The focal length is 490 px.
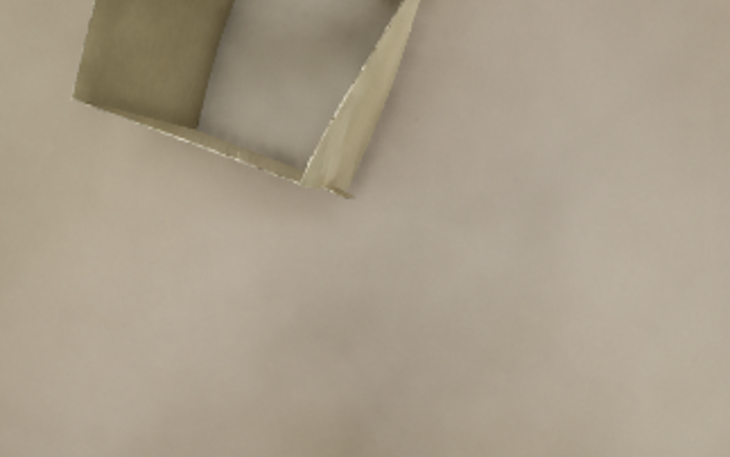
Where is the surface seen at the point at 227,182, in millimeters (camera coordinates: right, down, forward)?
(-70, -23, 264)

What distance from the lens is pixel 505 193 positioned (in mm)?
253

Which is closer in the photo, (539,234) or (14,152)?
(539,234)

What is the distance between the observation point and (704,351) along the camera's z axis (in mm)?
248

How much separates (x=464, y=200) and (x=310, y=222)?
81mm

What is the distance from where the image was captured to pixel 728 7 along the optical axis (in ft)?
0.79

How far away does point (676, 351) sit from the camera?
0.25 meters

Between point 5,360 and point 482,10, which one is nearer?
point 482,10

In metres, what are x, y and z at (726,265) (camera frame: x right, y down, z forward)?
(0.192, 0.020, 0.245)

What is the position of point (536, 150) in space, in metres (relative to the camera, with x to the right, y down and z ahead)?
(0.089, -0.039, 0.251)

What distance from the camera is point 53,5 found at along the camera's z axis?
0.27 metres

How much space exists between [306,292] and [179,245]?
7.1 cm

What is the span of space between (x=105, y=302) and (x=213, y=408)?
0.267 ft

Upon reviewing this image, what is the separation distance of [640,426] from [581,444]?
3.4cm

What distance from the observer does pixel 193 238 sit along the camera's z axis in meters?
0.27

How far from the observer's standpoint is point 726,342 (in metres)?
0.25

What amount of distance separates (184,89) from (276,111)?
0.04 metres

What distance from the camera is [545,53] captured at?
9.77 inches

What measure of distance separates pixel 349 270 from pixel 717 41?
8.56 inches

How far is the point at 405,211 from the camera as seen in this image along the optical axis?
10.14 inches
